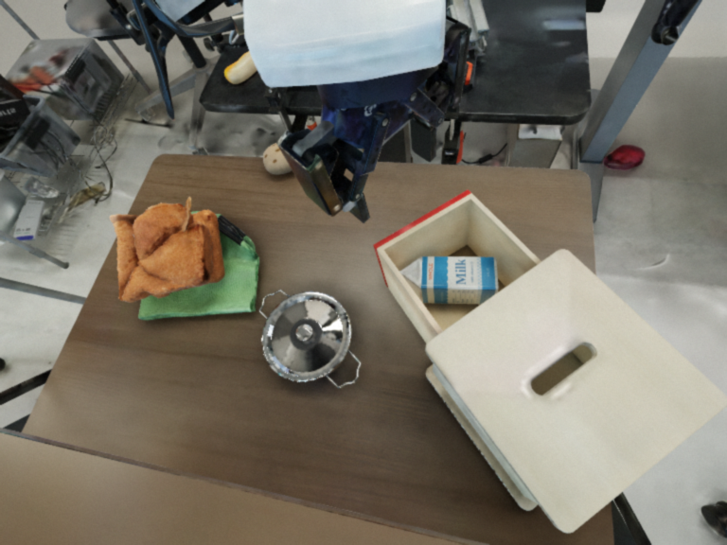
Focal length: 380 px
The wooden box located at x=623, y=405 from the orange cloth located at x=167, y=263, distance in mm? 444
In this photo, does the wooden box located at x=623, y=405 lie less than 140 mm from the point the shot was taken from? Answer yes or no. no
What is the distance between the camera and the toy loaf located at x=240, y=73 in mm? 617
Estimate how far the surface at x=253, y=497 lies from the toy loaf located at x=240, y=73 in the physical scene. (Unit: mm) 612
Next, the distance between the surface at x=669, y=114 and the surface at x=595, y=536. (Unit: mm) 1542
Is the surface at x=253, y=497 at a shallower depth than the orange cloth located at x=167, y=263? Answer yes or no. yes
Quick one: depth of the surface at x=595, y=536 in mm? 325
